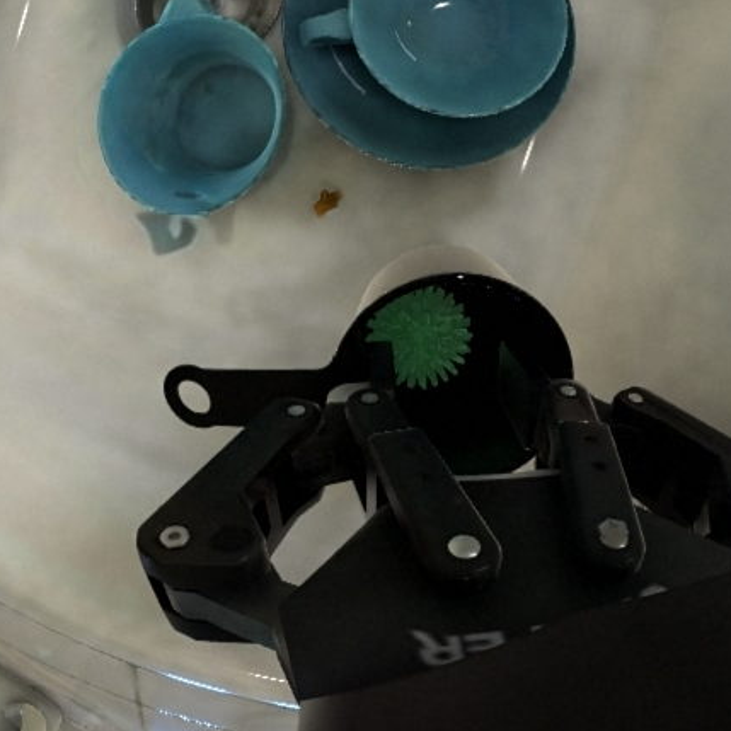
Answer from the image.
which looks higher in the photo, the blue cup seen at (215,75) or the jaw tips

The blue cup seen at (215,75)

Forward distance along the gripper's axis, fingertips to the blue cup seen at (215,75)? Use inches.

4.9 inches

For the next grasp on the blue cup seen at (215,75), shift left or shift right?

Left

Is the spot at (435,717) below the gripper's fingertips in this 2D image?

Yes

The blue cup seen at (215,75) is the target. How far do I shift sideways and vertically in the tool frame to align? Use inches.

4.5 inches to the left / 4.8 inches up

